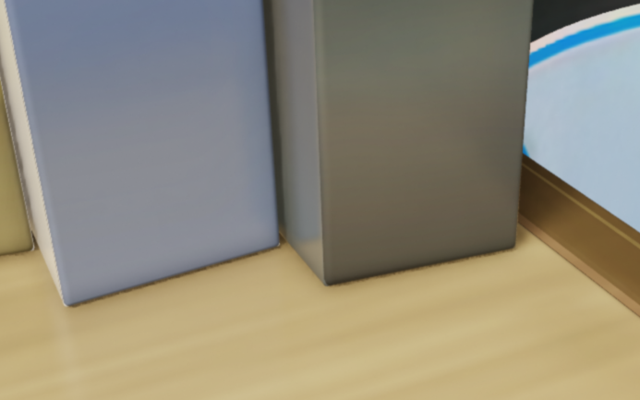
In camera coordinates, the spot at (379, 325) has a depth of 14.3 cm.
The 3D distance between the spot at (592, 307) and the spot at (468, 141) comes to 2.9 cm.
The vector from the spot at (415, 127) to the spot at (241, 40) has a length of 2.7 cm.
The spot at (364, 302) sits 14.8 cm from the camera.
